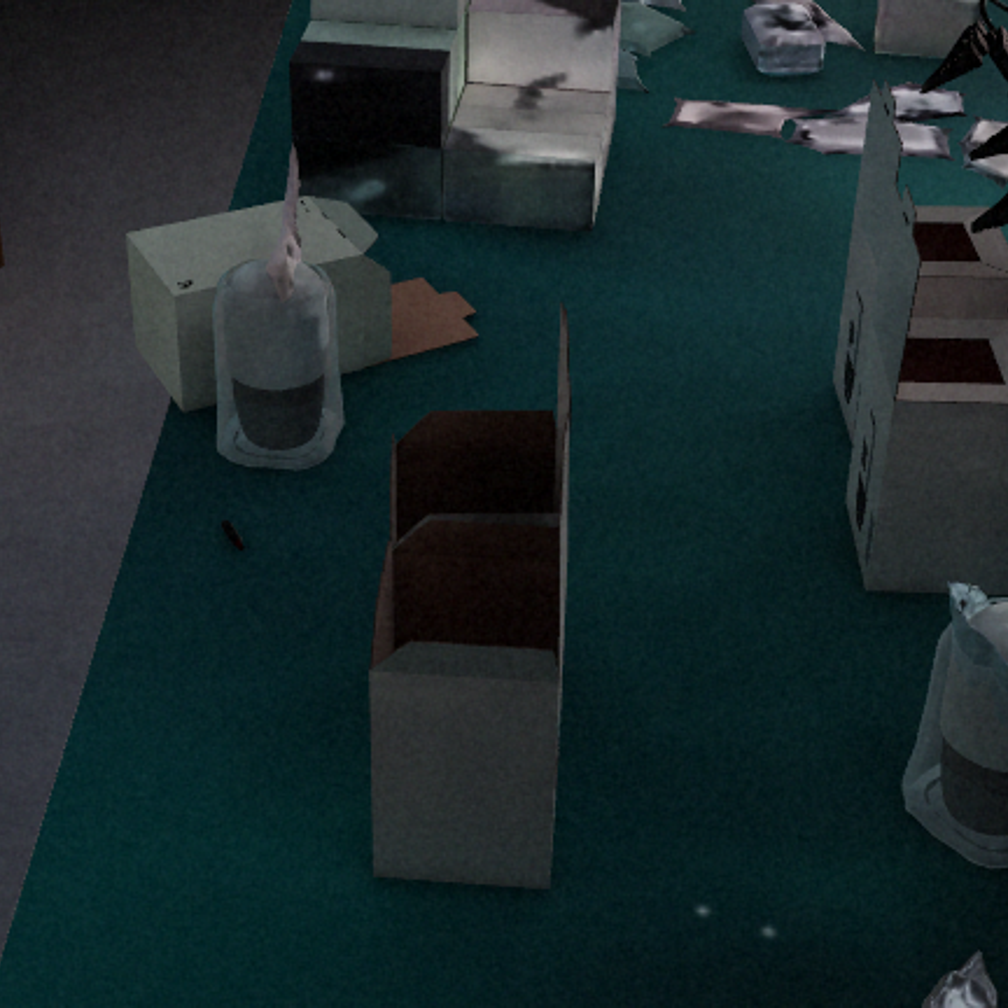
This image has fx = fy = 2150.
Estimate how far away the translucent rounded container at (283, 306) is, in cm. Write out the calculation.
Real span ~ 13.1 cm
Edges: (212, 309), (335, 305)
Span in the image = sqrt((335 - 212)**2 + (309 - 305)**2) = 123 px
Depth = focal length * real span / span in the image = 2150 * 13.1 / 123 = 229.0 cm
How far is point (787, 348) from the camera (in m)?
2.587
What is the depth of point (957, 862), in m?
1.867
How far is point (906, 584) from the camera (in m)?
2.182
